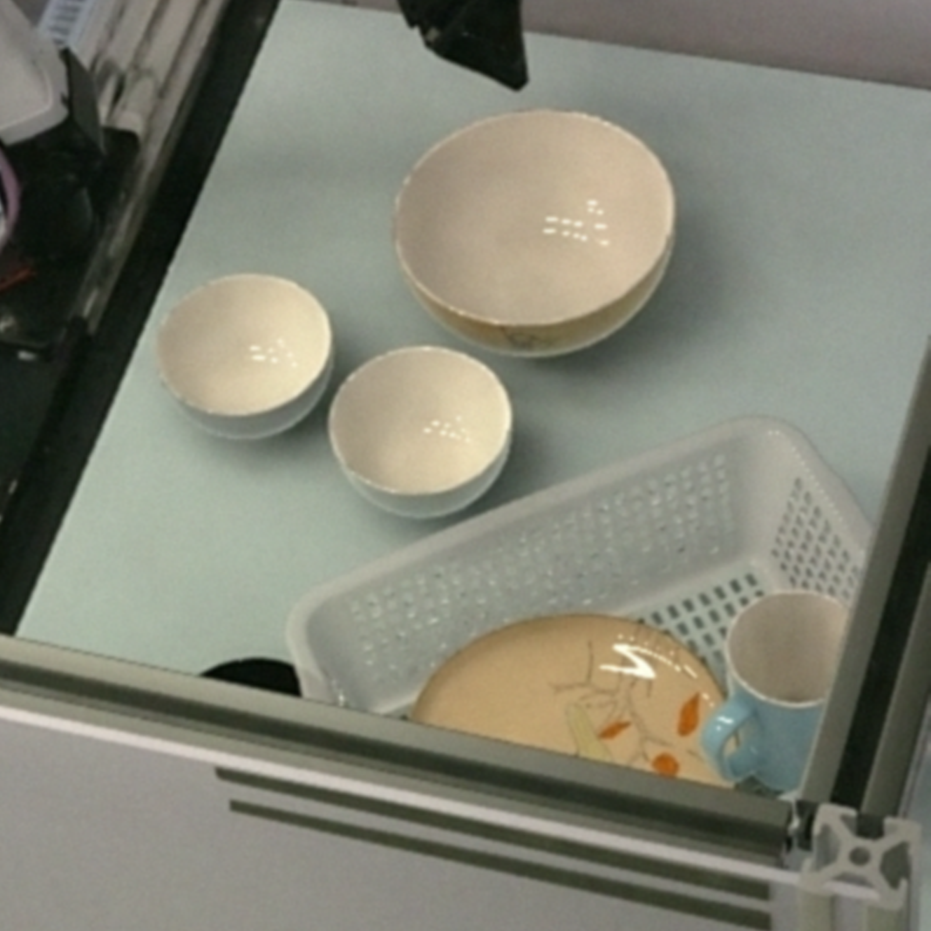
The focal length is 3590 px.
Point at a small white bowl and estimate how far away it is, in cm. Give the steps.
Location: (442, 437)
Edges: (328, 432), (511, 432)
Span in pixels = 511 − 328 = 183 px
True span ≈ 11.8 cm
Distance from the camera = focal length × true span ÷ span in pixels = 3590 × 11.8 ÷ 183 = 231.5 cm
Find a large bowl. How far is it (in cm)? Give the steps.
Location: (517, 205)
Edges: (391, 232), (675, 232)
Span in pixels = 675 − 391 = 284 px
True span ≈ 18.7 cm
Distance from the camera = focal length × true span ÷ span in pixels = 3590 × 18.7 ÷ 284 = 236.4 cm
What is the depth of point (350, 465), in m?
2.357
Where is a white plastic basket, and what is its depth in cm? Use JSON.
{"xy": [327, 662], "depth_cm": 222.4}
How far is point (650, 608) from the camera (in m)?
2.288
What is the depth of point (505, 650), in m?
2.265
